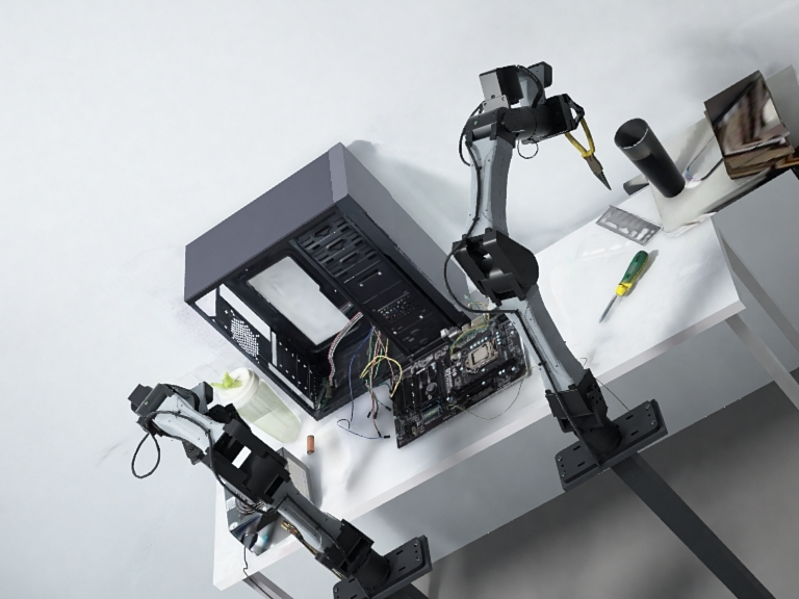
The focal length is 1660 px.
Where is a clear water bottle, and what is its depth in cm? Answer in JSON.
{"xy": [262, 405], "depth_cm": 339.8}
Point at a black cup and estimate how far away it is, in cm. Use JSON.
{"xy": [668, 184], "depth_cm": 314.3}
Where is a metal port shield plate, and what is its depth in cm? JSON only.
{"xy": [628, 217], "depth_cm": 324.2}
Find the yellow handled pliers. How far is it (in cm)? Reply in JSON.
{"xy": [596, 167], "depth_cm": 302.1}
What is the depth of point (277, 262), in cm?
340.7
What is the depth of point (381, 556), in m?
3.022
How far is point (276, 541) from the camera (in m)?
3.291
